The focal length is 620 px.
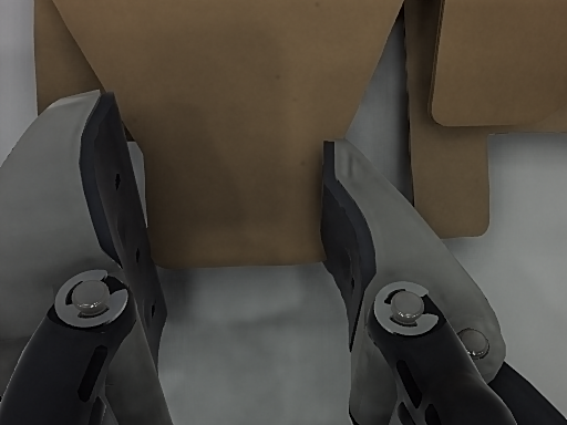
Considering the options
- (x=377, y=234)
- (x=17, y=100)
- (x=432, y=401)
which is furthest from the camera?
(x=17, y=100)

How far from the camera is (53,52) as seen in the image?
0.117m

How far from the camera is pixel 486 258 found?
0.484 ft

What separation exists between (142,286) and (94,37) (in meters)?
0.047

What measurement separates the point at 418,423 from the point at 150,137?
0.071m

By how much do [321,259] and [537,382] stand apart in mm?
69

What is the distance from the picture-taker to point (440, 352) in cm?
7.8

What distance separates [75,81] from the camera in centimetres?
11.7

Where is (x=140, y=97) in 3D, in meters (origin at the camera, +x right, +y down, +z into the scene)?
(-0.027, -0.021, 0.116)

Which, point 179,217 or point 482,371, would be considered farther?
point 179,217

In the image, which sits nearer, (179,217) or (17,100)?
(179,217)

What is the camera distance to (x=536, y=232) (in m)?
0.148

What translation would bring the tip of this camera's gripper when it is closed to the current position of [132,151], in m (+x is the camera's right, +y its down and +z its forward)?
(-0.026, -0.003, 0.013)

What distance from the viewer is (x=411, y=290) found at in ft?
0.282

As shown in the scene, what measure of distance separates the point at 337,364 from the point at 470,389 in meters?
0.078

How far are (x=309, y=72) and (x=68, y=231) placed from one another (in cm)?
5.7

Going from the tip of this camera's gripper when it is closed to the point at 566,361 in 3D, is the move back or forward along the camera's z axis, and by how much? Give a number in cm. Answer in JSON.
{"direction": "forward", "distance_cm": 2.1}

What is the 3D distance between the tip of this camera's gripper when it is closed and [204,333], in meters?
0.044

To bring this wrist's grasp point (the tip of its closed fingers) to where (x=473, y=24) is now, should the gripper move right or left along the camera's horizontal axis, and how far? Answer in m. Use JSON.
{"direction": "right", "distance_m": 0.047}

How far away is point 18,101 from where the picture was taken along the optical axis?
14.0 centimetres

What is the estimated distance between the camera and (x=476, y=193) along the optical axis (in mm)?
135

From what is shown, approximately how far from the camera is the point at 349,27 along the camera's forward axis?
0.117 m

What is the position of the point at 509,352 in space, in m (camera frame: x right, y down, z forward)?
(0.054, 0.033, 0.149)

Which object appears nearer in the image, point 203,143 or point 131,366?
point 131,366

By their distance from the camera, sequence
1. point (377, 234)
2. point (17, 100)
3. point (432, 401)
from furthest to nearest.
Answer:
point (17, 100), point (377, 234), point (432, 401)

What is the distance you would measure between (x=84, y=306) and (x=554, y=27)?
0.110 metres

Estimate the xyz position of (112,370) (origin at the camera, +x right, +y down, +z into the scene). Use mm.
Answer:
(-22, 21, 82)
